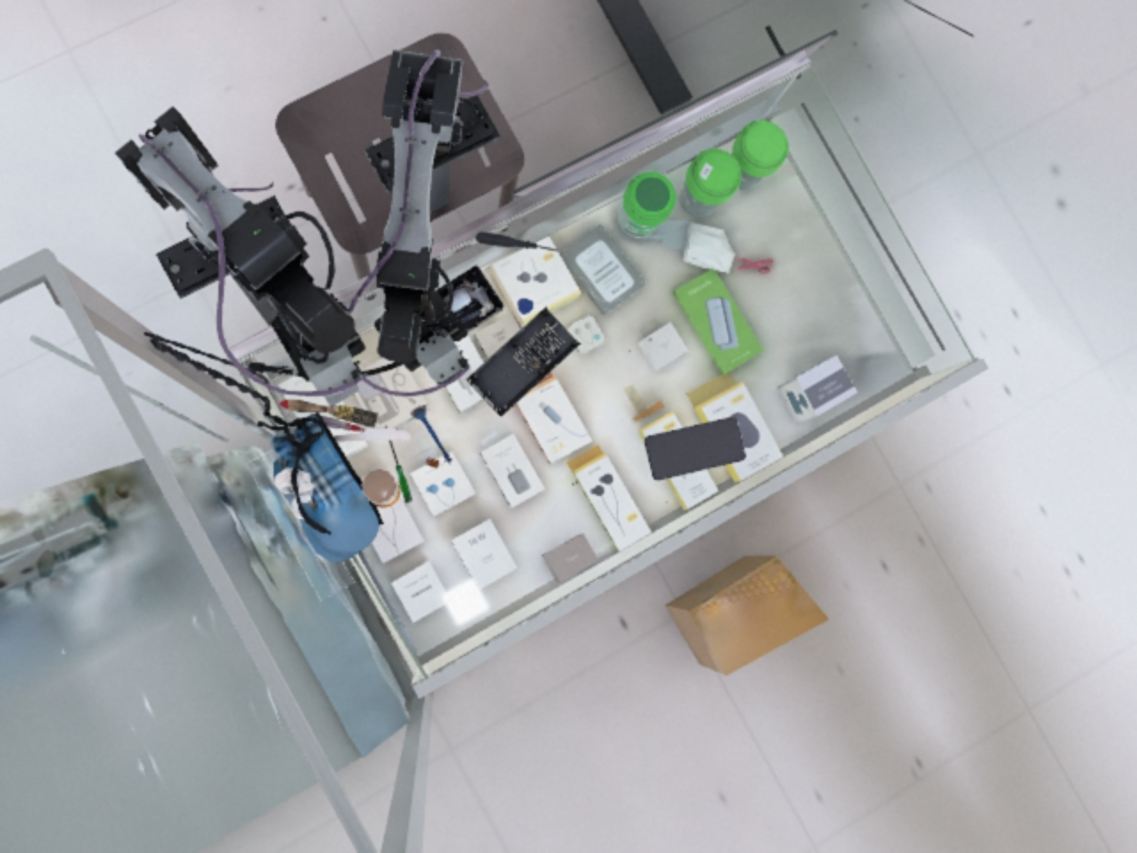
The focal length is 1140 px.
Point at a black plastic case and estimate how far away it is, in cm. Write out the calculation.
Position in the image: (507, 366)
Opposite edges: (483, 398), (562, 325)
Apparent size = √((562 − 483)² + (398 − 325)²) = 108 px
Physical size ≈ 18.0 cm
Distance from the camera = focal length × physical size / apparent size = 1140 × 18.0 / 108 = 190.0 cm
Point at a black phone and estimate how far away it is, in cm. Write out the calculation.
Position in the image: (722, 450)
Opposite edges: (648, 459), (742, 437)
Apparent size = √((742 − 648)² + (459 − 437)²) = 97 px
Physical size ≈ 16.3 cm
Distance from the camera = focal length × physical size / apparent size = 1140 × 16.3 / 97 = 191.6 cm
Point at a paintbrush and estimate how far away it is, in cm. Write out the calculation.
Position in the image: (302, 407)
Opposite edges: (282, 400), (376, 420)
Apparent size = √((376 − 282)² + (420 − 400)²) = 96 px
Physical size ≈ 15.1 cm
Distance from the camera = focal length × physical size / apparent size = 1140 × 15.1 / 96 = 179.3 cm
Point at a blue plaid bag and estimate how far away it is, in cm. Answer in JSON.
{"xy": [334, 493], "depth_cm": 177.8}
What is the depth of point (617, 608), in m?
2.592
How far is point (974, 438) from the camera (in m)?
2.731
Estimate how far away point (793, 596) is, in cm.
237.5
